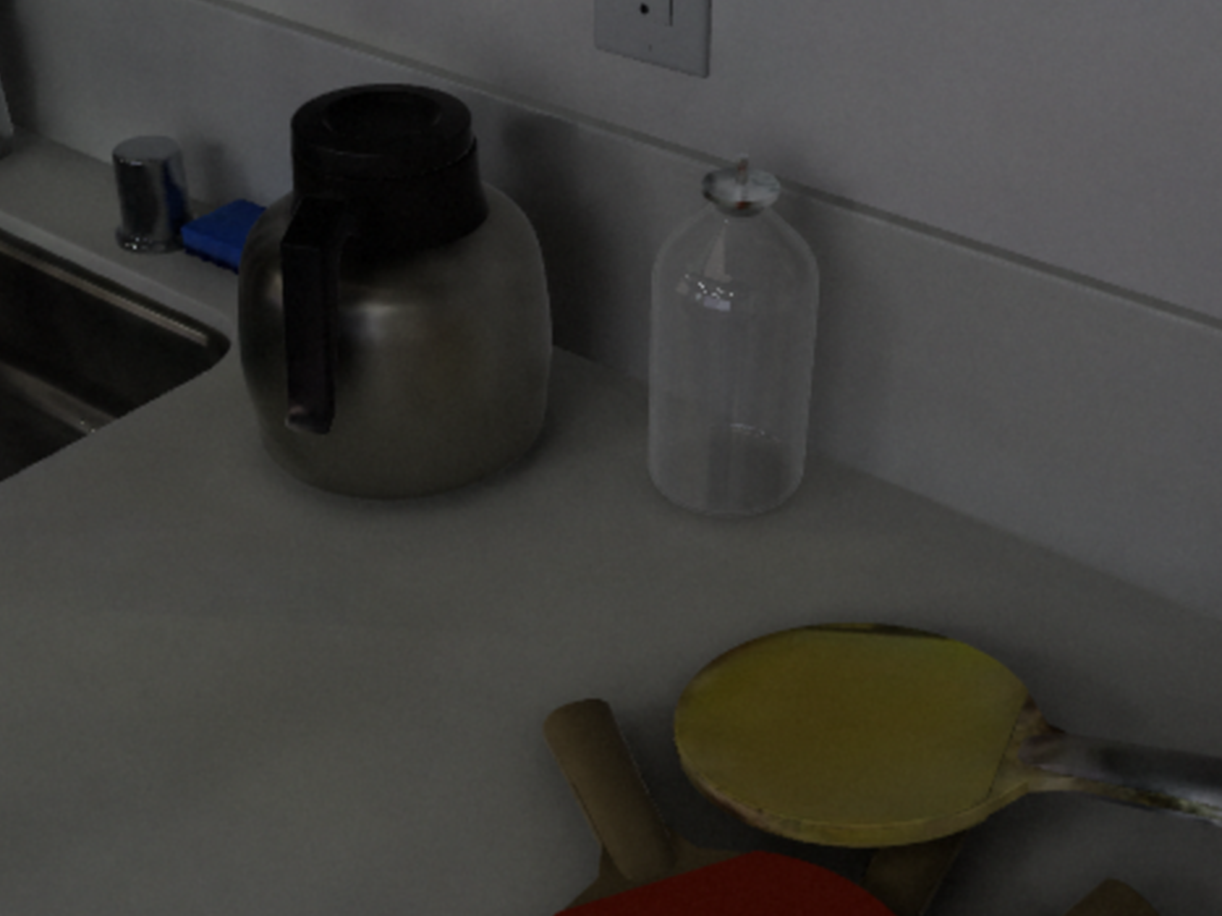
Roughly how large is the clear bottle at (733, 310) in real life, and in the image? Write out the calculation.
Physical span ≈ 18.9 cm
Opposite edges: (727, 518), (739, 154)
Apparent span = sqrt((739 - 727)^2 + (518 - 154)^2) = 364 px
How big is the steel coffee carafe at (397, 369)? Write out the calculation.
Physical span ≈ 16.9 cm
Opposite edges: (384, 178), (406, 499)
Apparent span = sqrt((406 - 384)^2 + (499 - 178)^2) = 322 px
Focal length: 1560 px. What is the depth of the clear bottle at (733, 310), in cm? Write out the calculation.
Distance from the camera = focal length * physical span / apparent span = 1560 * 18.9 / 364 = 81.0 cm
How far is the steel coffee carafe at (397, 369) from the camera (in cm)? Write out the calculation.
Distance from the camera = focal length * physical span / apparent span = 1560 * 16.9 / 322 = 81.9 cm
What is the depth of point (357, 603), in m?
0.74
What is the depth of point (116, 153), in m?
1.00
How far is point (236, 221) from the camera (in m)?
1.03
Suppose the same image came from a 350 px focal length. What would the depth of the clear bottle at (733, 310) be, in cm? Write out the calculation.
Distance from the camera = focal length * physical span / apparent span = 350 * 18.9 / 364 = 18.2 cm
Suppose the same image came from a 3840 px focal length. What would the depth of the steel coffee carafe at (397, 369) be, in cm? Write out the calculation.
Distance from the camera = focal length * physical span / apparent span = 3840 * 16.9 / 322 = 201.5 cm
